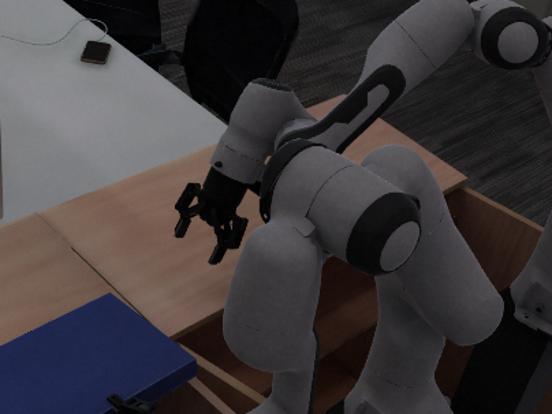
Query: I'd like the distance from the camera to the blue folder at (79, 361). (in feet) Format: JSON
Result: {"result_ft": 5.1}
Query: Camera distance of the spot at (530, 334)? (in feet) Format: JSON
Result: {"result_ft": 6.3}
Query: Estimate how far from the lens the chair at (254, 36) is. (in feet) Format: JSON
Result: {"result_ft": 9.4}
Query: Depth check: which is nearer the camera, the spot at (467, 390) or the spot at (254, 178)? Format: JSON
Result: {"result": "spot at (254, 178)"}
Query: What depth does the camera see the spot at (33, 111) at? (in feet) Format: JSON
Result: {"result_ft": 8.0}
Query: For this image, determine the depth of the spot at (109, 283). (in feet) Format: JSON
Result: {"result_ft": 5.9}
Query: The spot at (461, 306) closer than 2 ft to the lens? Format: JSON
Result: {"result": false}
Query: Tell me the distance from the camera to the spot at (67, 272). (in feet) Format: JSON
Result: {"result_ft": 5.9}
